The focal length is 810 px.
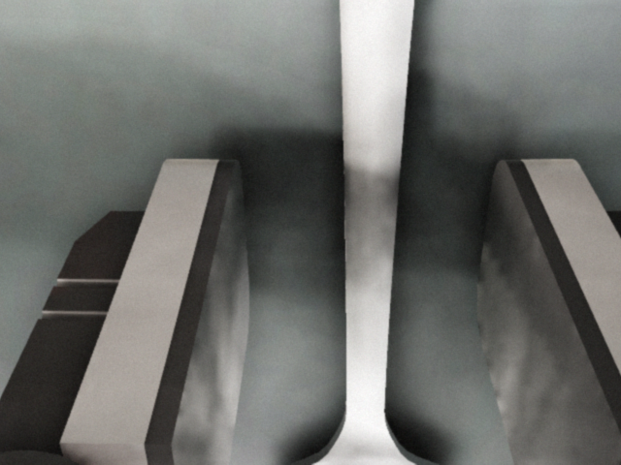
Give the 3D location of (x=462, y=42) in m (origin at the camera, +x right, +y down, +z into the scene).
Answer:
(0.014, -0.018, 0.077)

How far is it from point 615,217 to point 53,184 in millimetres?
57

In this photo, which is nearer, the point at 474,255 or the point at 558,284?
the point at 558,284

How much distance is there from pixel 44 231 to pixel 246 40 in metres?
0.03

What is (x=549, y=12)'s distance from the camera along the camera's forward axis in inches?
2.95

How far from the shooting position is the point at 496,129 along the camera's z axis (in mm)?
82

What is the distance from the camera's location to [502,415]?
7.8 cm

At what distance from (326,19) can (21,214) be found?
0.04m

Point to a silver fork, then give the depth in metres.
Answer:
[371,68], 0.073 metres

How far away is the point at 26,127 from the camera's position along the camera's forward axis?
0.271ft

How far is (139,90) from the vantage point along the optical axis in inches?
3.16

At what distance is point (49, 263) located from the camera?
0.09 meters

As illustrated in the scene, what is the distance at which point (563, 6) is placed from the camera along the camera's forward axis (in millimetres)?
75

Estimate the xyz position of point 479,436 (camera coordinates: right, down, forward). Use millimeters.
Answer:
(23, 27, 108)

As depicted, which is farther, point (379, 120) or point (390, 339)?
point (390, 339)

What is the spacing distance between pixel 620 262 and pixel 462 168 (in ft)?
0.08

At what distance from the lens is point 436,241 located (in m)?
0.09
